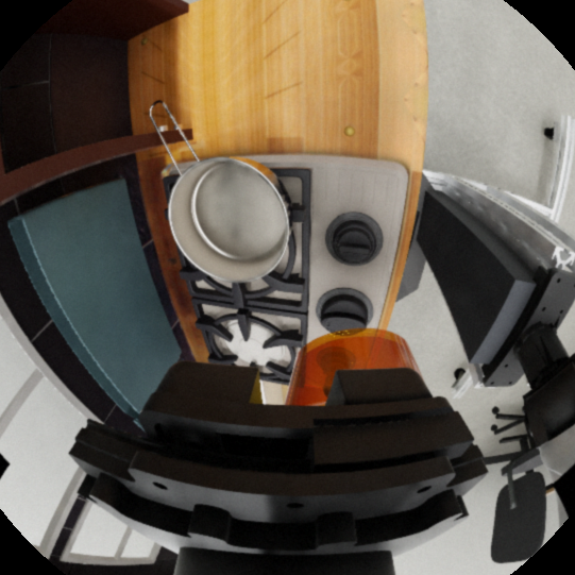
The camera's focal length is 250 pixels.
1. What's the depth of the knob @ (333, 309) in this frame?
That's 24.7 cm.
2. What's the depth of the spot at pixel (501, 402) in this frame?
That's 112.3 cm.
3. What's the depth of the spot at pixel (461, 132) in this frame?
That's 51.6 cm.
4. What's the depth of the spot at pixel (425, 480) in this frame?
That's 2.4 cm.
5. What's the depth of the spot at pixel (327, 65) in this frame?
That's 14.3 cm.
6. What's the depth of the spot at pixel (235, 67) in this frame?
That's 15.5 cm.
